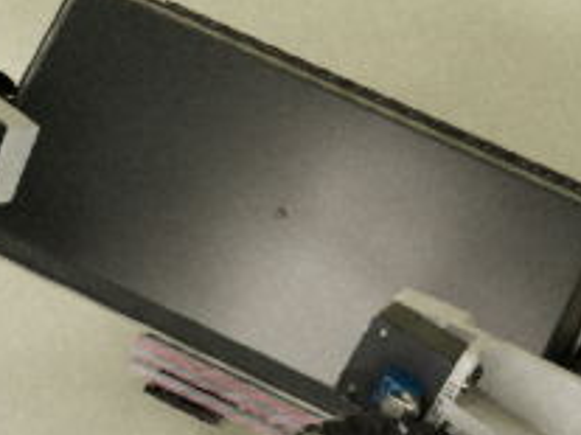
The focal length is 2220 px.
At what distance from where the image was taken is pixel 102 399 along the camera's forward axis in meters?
1.024

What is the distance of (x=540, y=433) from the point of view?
697 millimetres

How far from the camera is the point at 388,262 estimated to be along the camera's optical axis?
2.616 feet

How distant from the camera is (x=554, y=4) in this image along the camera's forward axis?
1.038 m

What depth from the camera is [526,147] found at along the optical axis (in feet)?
3.359

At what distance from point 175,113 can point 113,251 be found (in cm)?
5.6

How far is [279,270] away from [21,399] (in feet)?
0.873

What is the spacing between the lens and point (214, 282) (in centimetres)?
80.4

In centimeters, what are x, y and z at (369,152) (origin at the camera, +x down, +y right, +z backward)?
(-2.4, 2.9, -80.8)

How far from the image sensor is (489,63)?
103.6cm

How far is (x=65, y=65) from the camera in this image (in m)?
0.829

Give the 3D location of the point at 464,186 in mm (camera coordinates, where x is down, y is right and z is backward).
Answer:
(-11, 63, -800)

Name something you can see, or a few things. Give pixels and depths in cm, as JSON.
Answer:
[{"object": "red striped straw", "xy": [178, 385], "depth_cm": 97.6}]
